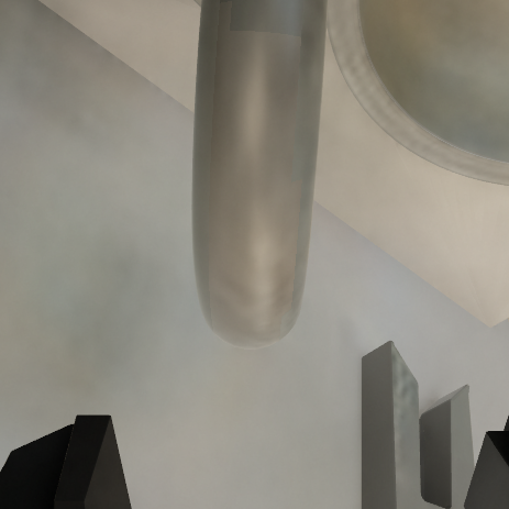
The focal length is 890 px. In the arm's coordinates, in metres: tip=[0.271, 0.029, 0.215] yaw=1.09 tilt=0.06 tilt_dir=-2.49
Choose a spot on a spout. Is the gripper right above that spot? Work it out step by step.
Spout: at (252, 107)
Going straight down, the gripper lands: above the image
Offset right in the image ≈ -0.008 m
Offset up in the image ≈ 0.025 m (measured in the arm's xy plane; from this camera angle, the point appears below the landing spot)
Image right, in the arm's axes = (cos(yaw), sin(yaw)) = (cos(1.09), sin(1.09)) = (0.462, 0.887)
Image up, in the arm's axes = (-sin(yaw), cos(yaw)) = (-0.887, 0.462)
Move = offset right · image right + offset up · image up = -0.008 · (0.462, 0.887) + 0.025 · (-0.887, 0.462) = (-0.026, 0.004) m
Target = tip + move = (0.271, 0.029) + (-0.026, 0.004) = (0.245, 0.033) m
Length of the move = √((-0.026)² + 0.004²) = 0.026 m
Lined up (within 0.02 m)? 0.026 ≥ 0.02, so no
